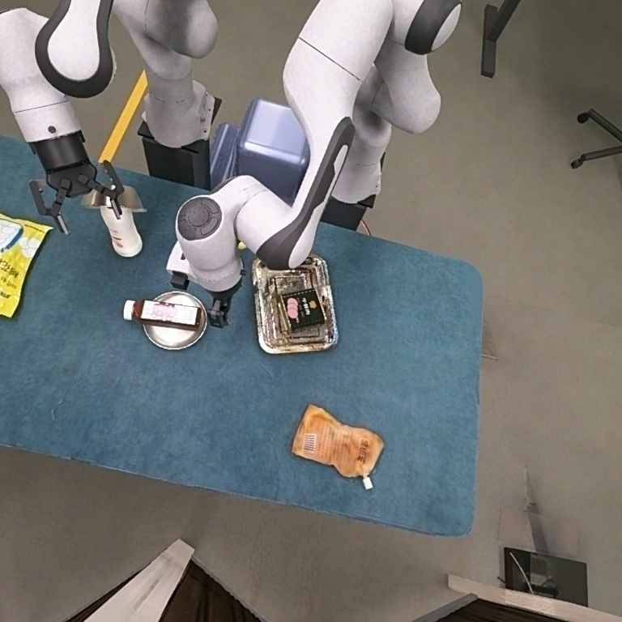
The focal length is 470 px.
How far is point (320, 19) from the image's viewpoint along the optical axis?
62.7 centimetres

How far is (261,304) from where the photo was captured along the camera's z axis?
113.3 centimetres

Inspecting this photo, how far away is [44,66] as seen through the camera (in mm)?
655

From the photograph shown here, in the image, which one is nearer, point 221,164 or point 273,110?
point 273,110

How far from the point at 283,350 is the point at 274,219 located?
1.427 feet

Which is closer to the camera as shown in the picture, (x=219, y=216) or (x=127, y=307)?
(x=219, y=216)

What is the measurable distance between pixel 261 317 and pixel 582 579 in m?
1.558

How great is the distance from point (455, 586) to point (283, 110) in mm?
1641

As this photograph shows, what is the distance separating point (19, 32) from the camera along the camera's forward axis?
2.267 feet

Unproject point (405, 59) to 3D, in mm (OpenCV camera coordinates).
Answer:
(174, -463, 865)

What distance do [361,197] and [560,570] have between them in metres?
1.509

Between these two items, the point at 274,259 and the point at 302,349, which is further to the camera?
the point at 302,349

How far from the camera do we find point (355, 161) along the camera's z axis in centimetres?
117.6

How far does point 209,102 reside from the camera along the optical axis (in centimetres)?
134.1

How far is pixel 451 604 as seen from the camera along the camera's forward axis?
146.1 centimetres

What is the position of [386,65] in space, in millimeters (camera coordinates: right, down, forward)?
(143, -464, 887)

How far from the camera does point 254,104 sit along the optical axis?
134.7cm
